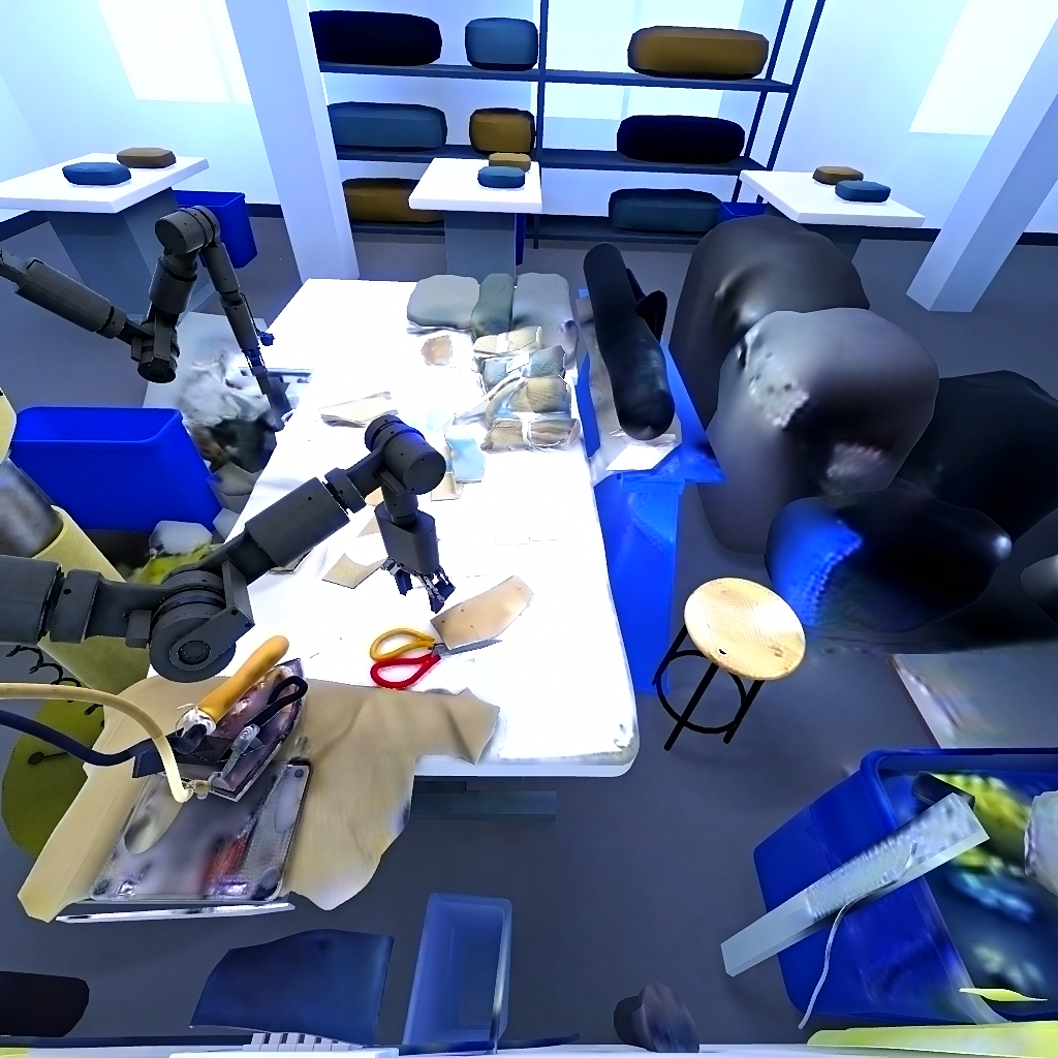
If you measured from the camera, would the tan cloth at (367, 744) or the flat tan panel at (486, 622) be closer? The tan cloth is closest.
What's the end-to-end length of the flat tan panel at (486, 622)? Around 18.9 cm, longest side.
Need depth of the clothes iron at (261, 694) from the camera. About 73.7 cm.
